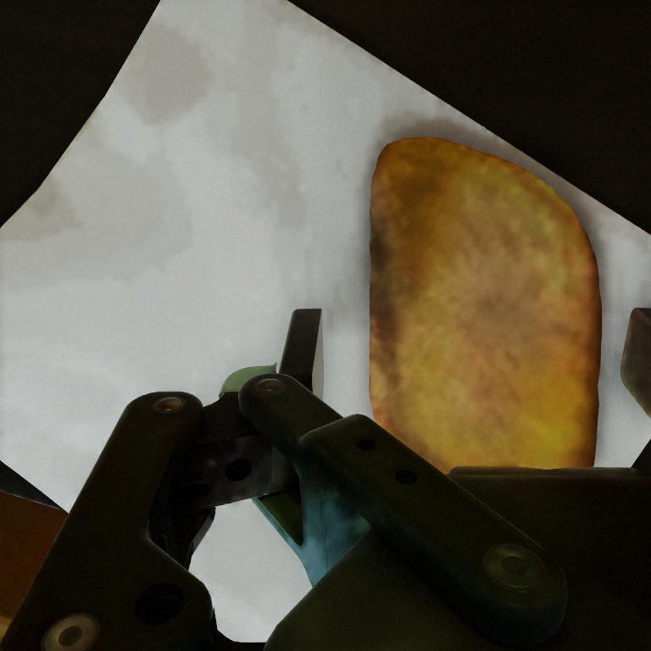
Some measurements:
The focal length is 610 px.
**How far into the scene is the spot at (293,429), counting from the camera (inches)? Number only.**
4

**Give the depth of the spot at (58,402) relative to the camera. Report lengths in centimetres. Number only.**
18

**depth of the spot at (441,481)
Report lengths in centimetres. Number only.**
8

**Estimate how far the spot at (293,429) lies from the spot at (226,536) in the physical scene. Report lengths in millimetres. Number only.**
88

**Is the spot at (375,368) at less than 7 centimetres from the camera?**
Nope.

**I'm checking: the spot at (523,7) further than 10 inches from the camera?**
Nope.

